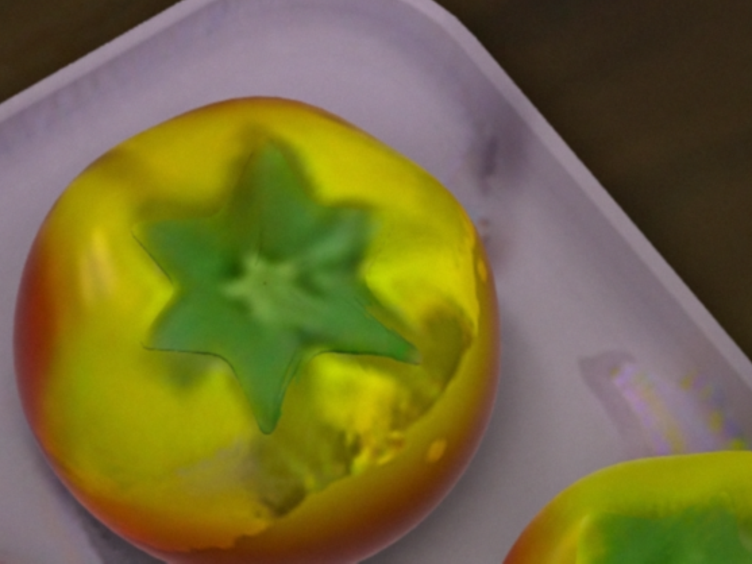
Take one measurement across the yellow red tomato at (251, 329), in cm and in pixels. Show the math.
Physical size: about 7.2 cm
Edges: (13, 329), (500, 329)
Apparent size = 500 - 13 = 487 px
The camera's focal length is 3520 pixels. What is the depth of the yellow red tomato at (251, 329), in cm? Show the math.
Distance = focal length * physical size / apparent size = 3520 * 7.2 / 487 = 52.0 cm
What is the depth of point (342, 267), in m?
0.505
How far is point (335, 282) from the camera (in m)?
0.505
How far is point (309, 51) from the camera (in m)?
0.590
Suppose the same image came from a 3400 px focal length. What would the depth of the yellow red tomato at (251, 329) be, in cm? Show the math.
Distance = focal length * physical size / apparent size = 3400 * 7.2 / 487 = 50.3 cm
